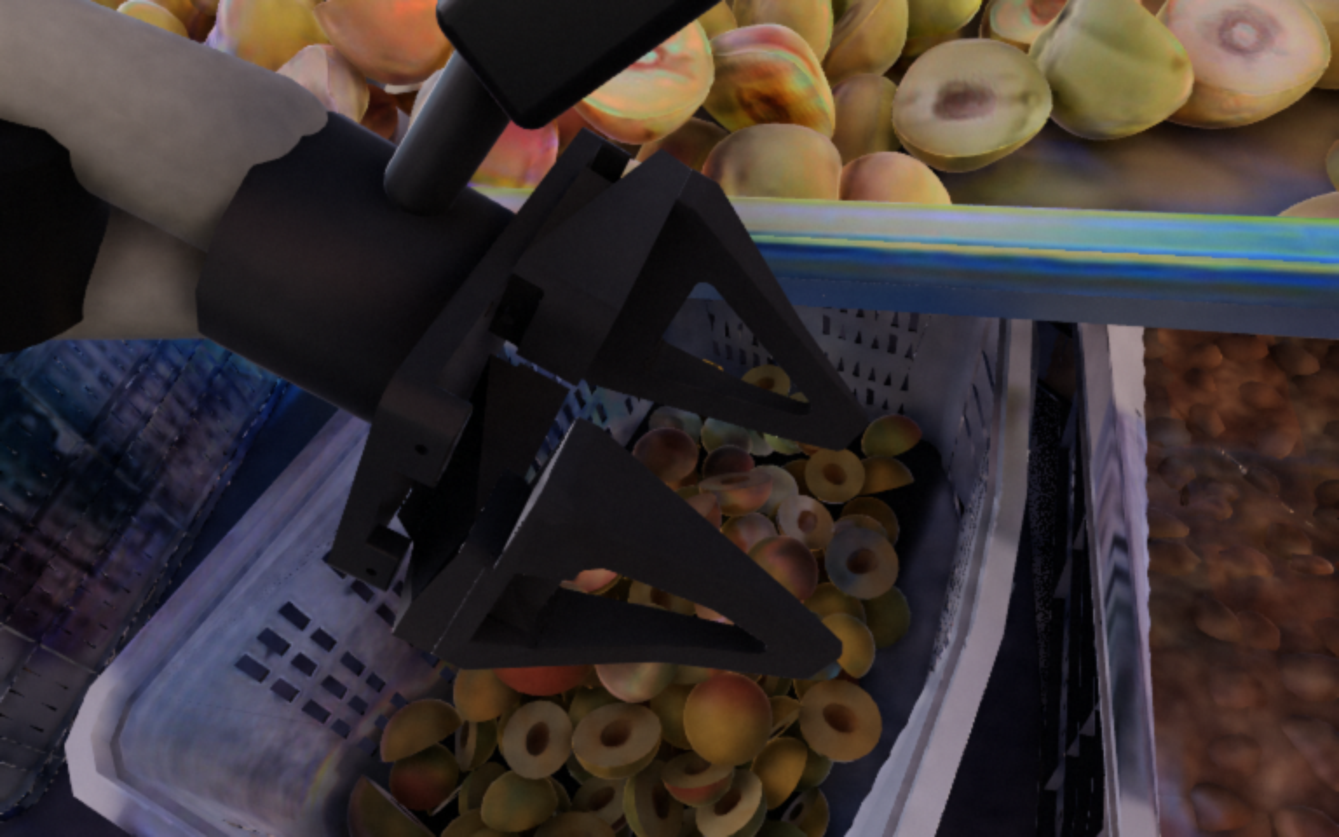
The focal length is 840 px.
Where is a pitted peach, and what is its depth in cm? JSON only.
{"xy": [625, 731], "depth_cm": 52.6}
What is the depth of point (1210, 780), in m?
0.423
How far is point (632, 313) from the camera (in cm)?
22.2
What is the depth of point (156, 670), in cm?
41.1
